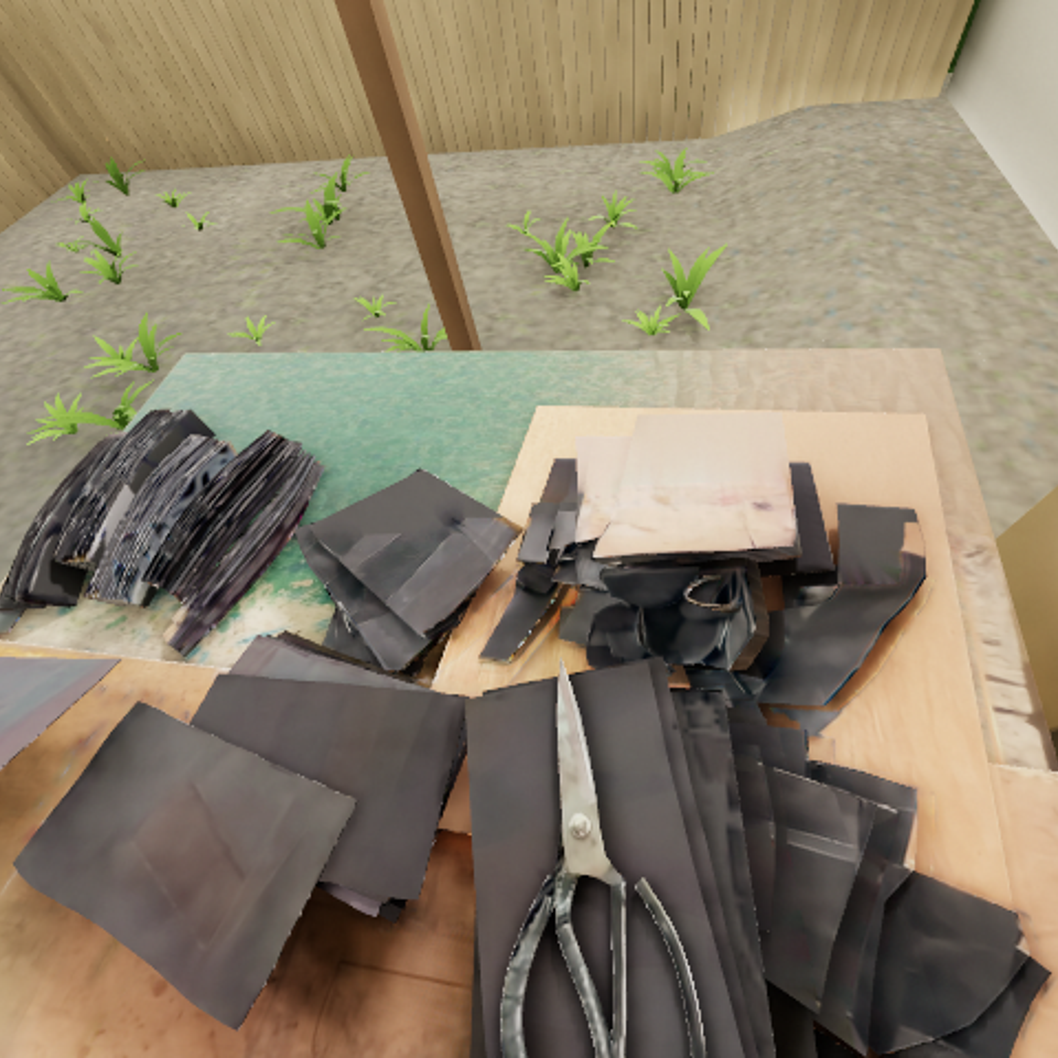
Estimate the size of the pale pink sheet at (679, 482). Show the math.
True span ~ 16.2 cm
Edges: (577, 488), (791, 477)
Span in pixels = sqrt((791 - 577)**2 + (488 - 477)**2) = 214 px
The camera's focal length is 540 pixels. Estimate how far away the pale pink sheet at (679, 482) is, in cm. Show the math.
Depth = focal length * true span / span in pixels = 540 * 16.2 / 214 = 40.9 cm
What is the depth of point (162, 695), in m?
0.504
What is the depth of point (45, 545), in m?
0.593
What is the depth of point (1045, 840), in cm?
38.1
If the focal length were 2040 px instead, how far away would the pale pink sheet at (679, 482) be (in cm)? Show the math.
Depth = focal length * true span / span in pixels = 2040 * 16.2 / 214 = 154.4 cm
